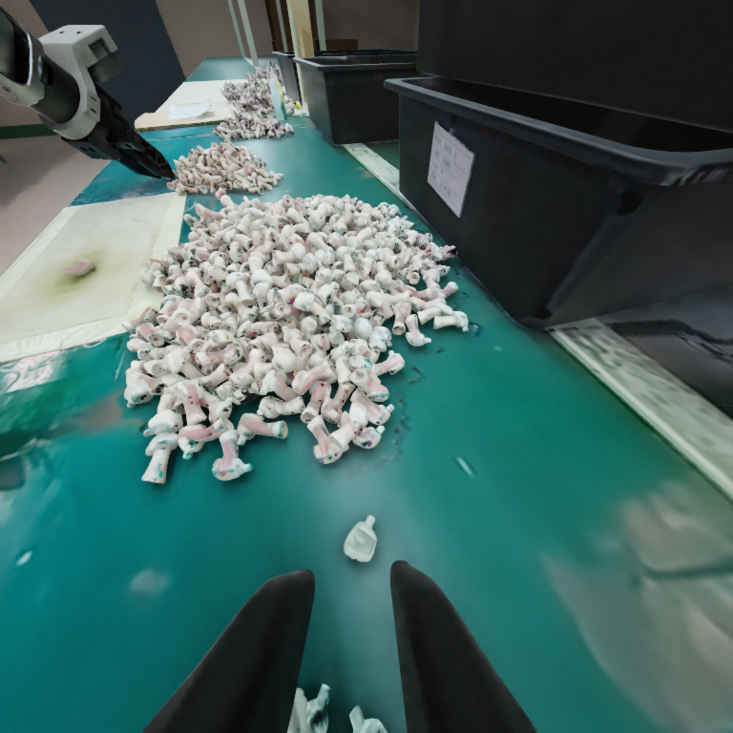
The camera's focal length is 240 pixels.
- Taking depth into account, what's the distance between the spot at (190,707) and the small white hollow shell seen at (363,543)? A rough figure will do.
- approx. 0.07 m
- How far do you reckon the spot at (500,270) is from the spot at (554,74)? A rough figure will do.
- approx. 0.13 m
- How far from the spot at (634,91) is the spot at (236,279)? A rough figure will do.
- approx. 0.24 m
